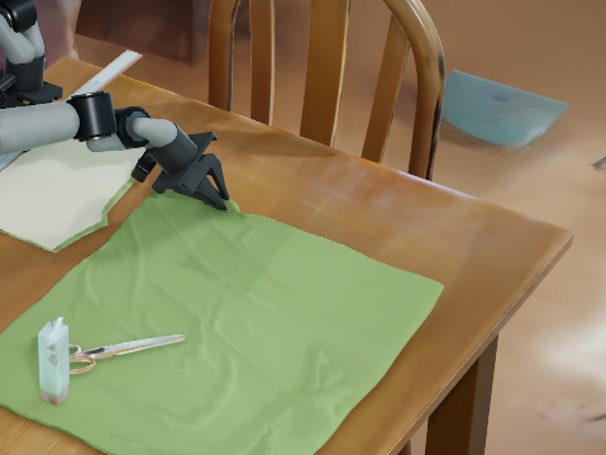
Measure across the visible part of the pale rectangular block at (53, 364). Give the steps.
Real size ≈ 10.0 cm
Edges: (52, 319), (55, 395)
Size in the image = sqrt((55 - 52)^2 + (395 - 319)^2) = 76 px
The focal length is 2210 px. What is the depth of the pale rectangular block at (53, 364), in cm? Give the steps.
Depth = focal length * real size / size in the image = 2210 * 10.0 / 76 = 290.8 cm
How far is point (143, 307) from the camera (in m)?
3.007
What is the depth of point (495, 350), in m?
3.285
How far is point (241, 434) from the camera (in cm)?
279.8
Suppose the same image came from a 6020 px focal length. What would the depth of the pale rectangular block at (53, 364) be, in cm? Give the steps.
Depth = focal length * real size / size in the image = 6020 * 10.0 / 76 = 792.1 cm
